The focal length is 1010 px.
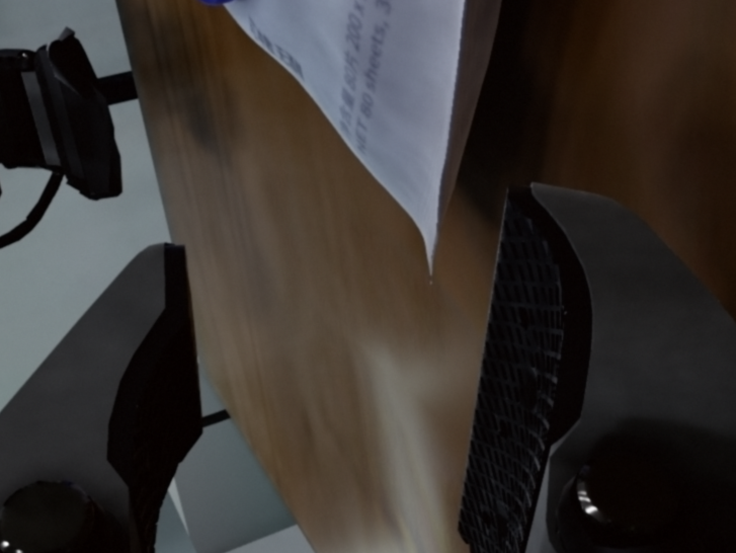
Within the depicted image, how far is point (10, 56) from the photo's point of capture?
399 millimetres

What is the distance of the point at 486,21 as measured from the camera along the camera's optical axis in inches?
6.53

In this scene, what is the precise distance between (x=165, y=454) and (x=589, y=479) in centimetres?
5.5

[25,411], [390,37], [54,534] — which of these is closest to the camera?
[54,534]

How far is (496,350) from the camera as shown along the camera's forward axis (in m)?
0.112

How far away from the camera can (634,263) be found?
0.303ft

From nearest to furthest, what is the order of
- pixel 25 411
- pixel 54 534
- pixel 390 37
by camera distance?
1. pixel 54 534
2. pixel 25 411
3. pixel 390 37

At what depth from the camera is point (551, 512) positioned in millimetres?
85

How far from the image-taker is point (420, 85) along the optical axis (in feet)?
0.588

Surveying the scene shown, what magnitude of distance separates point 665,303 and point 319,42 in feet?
0.413

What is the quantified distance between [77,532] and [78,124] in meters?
0.314

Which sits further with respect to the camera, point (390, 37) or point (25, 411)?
point (390, 37)

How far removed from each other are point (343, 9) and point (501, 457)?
0.097m

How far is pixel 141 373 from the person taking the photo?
10.6cm

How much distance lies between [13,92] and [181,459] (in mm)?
322

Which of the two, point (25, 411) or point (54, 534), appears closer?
point (54, 534)

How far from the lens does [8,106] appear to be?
41.2 cm

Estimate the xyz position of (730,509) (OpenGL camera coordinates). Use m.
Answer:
(0.033, -0.021, -0.091)

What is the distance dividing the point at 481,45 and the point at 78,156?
0.252 metres

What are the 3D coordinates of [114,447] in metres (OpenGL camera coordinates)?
(-0.025, -0.017, -0.099)

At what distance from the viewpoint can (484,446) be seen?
122 millimetres

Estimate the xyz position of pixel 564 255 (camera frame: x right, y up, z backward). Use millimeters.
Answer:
(18, 2, -93)
